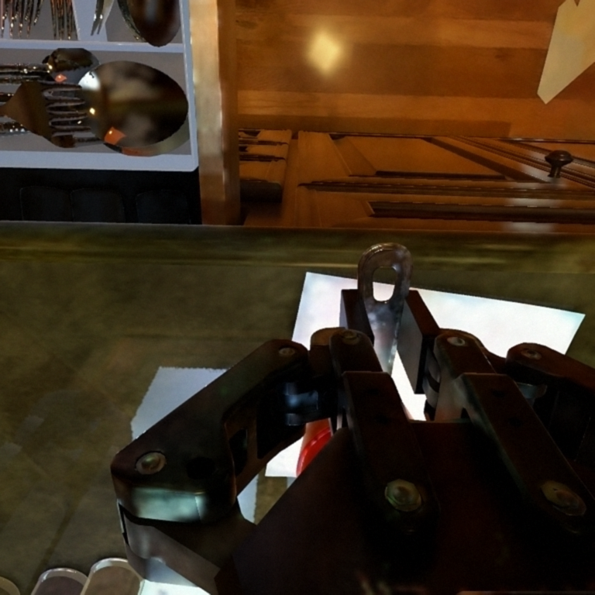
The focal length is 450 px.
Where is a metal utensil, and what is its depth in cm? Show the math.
Position in the image: (30, 93)
Edges: (44, 136), (47, 81)
Apparent span = √((47 − 44)² + (136 − 81)²) = 55 px
True span ≈ 3.8 cm
Distance from the camera = focal length × true span / apparent span = 450 × 3.8 / 55 = 31.1 cm
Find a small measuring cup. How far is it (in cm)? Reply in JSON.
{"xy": [387, 312], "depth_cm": 16.0}
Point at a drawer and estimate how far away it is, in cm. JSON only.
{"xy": [214, 104], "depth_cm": 29.2}
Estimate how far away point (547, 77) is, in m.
1.012
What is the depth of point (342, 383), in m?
0.103
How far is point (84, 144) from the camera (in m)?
0.346
